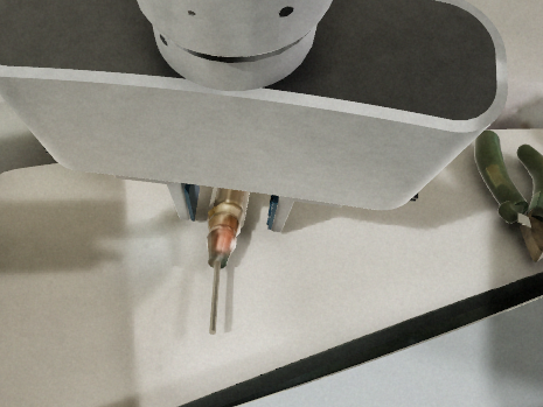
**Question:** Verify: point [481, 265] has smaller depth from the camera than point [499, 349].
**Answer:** no

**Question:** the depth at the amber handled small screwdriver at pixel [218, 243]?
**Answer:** 0.32 m

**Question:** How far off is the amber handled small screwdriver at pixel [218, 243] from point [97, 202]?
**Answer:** 0.09 m

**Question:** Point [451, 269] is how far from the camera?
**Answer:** 0.35 m

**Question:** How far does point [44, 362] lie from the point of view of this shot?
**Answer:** 0.26 m

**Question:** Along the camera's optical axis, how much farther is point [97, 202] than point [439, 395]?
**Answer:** 0.10 m

